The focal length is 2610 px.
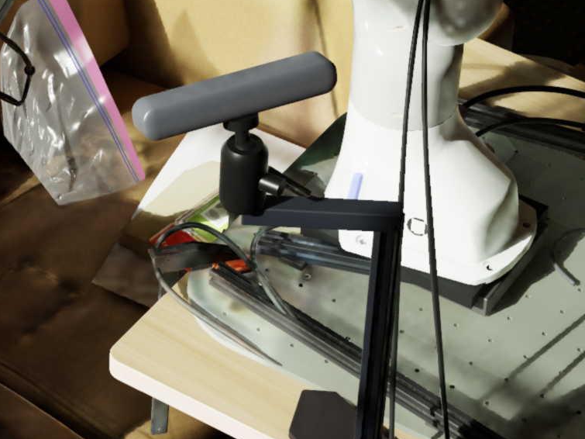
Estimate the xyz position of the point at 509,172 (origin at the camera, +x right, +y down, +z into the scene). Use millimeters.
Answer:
(223, -48, 2675)

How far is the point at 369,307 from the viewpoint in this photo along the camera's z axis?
2272 mm

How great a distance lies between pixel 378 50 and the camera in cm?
255.3

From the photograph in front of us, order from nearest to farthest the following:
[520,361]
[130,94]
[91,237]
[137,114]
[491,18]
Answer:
[137,114]
[491,18]
[520,361]
[91,237]
[130,94]

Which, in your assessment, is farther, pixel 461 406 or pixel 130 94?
pixel 130 94

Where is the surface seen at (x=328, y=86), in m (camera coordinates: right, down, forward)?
(0.030, -0.110, 2.165)

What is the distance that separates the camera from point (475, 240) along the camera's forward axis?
2.632m

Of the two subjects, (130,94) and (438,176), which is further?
(130,94)

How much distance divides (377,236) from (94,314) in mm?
876

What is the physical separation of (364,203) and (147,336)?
47.6 centimetres

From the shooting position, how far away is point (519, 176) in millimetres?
2823

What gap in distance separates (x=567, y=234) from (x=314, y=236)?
0.894 ft

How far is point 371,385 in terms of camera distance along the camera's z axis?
7.673 ft

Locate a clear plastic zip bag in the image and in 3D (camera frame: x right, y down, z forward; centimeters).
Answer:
(65, 101), at (-27.7, -14.3, 317.9)

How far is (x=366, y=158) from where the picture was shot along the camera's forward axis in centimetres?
263.0

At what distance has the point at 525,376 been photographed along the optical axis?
2.591m

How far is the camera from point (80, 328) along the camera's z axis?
3017 mm

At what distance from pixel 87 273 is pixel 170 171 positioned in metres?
0.164
